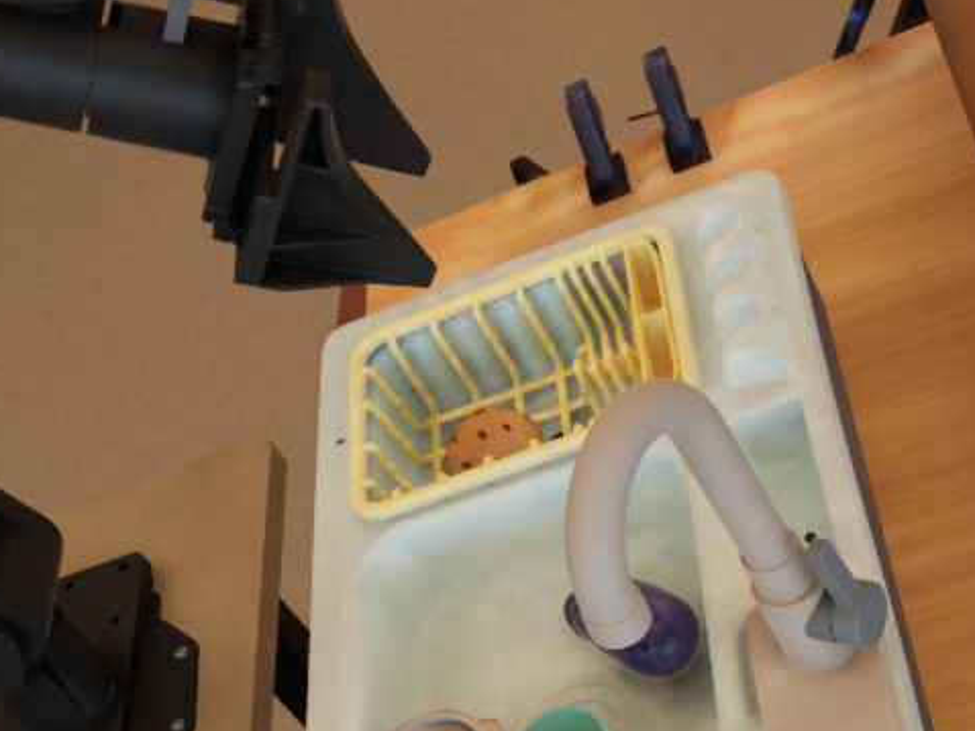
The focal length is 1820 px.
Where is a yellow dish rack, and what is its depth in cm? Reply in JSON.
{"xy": [655, 305], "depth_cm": 94.5}
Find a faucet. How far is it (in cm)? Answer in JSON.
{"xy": [802, 717], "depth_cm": 69.1}
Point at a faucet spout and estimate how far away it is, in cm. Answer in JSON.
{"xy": [810, 625], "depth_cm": 68.2}
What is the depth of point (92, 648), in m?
1.029
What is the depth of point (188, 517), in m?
1.136
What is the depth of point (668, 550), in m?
0.863
